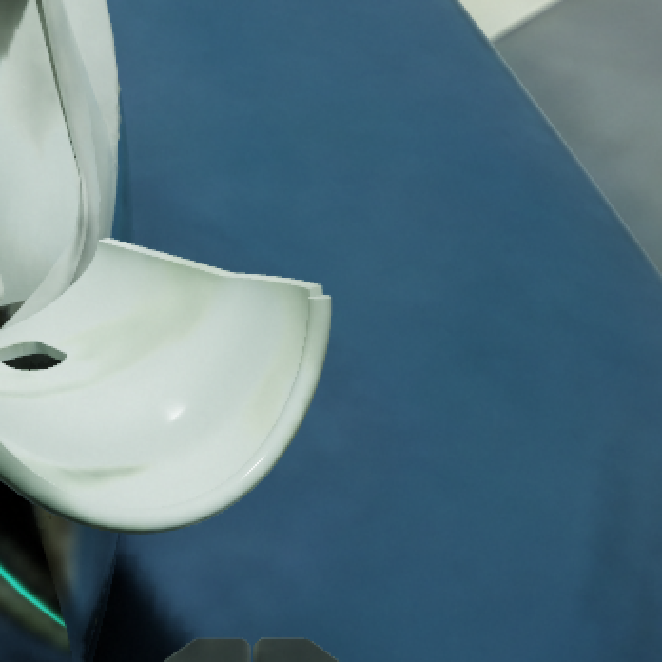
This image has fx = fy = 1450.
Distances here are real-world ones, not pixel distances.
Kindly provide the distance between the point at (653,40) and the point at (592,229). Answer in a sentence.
The straight-line distance between the point at (653,40) and the point at (592,229) is 2.7 inches.

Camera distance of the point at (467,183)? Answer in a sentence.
The depth of the point at (467,183) is 8.4 inches.

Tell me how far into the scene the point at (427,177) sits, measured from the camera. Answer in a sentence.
The point at (427,177) is at a depth of 8.4 inches.

